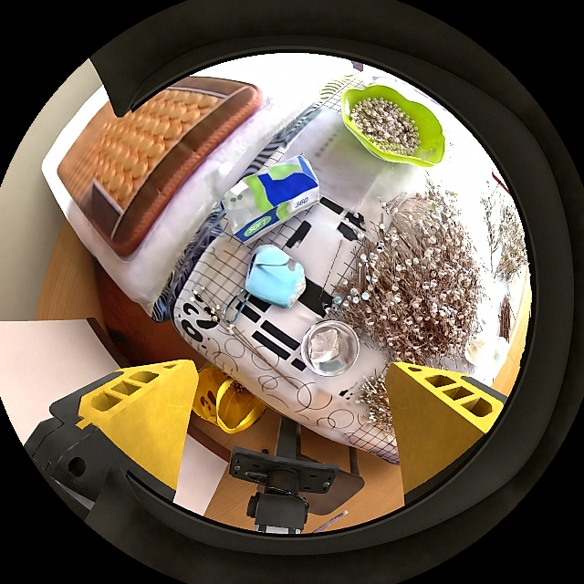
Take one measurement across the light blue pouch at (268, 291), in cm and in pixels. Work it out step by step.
Real span: about 8.1 cm
Opposite edges: (245, 280), (292, 303)
Span in pixels = sqrt((292 - 245)^2 + (303 - 280)^2) = 52 px
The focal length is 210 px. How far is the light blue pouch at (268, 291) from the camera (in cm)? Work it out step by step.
Distance = focal length * real span / span in pixels = 210 * 8.1 / 52 = 32.7 cm
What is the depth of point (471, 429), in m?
0.035
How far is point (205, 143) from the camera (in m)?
0.324
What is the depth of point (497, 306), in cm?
32.2
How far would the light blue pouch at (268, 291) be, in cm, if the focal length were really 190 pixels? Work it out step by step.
Distance = focal length * real span / span in pixels = 190 * 8.1 / 52 = 29.6 cm
